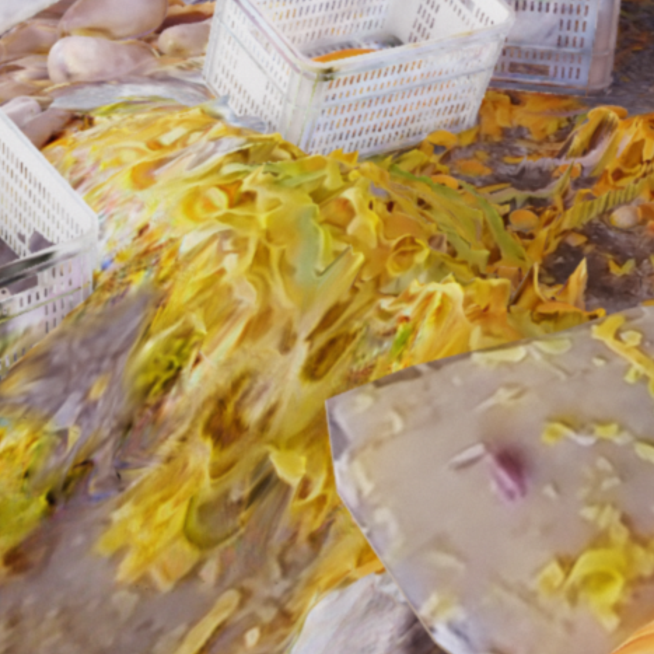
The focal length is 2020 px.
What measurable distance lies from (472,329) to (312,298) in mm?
277

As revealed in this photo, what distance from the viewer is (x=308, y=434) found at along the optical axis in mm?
3369

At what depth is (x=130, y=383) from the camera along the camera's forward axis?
3.33 meters

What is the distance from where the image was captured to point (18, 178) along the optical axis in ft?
11.87

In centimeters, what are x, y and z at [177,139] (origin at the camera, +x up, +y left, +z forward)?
(34.3, 27.4, 369.7)

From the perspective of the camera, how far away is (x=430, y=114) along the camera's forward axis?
4086 millimetres

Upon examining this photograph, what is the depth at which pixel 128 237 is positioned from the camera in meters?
3.52

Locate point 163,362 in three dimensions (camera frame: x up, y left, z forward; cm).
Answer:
(-5.7, 26.9, 333.1)

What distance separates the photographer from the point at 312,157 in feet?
11.95

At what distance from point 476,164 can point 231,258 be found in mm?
841

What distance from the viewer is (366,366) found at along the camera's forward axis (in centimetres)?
340.6

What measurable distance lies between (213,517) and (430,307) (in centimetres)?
50.8

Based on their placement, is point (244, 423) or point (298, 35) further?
point (298, 35)

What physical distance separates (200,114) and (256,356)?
0.61 meters

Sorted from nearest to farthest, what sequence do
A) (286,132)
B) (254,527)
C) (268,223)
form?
(254,527) < (268,223) < (286,132)

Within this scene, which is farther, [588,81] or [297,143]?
[588,81]

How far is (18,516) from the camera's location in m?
3.26
